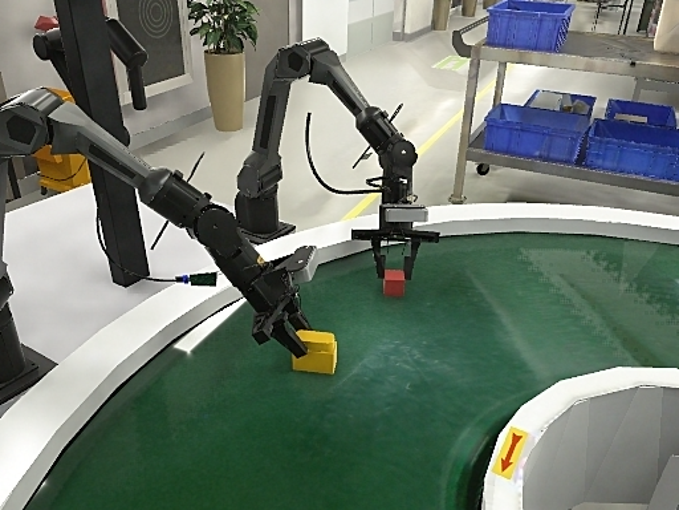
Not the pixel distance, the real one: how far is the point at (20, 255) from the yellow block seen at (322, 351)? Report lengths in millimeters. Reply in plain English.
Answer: The point at (20, 255) and the yellow block seen at (322, 351) are 760 mm apart.
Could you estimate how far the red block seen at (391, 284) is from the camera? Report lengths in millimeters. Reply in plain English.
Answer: The picture puts the red block seen at (391, 284) at a depth of 1081 mm.
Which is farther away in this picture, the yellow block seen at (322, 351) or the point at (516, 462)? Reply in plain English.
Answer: When the yellow block seen at (322, 351) and the point at (516, 462) are compared by camera distance, the farther is the yellow block seen at (322, 351).
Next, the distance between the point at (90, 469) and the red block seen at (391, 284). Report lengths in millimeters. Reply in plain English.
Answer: The 3D distance between the point at (90, 469) and the red block seen at (391, 284) comes to 570 mm.
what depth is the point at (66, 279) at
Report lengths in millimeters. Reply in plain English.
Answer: The distance from the camera to the point at (66, 279) comes out to 1167 mm.
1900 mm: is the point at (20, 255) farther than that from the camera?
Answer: No
